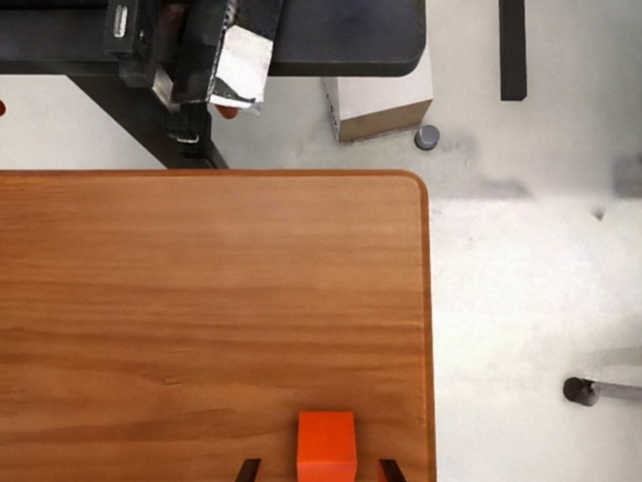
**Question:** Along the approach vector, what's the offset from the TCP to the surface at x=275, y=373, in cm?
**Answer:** 4.1cm

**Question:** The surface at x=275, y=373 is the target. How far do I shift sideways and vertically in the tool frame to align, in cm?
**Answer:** 2.4cm to the left, 3.6cm up

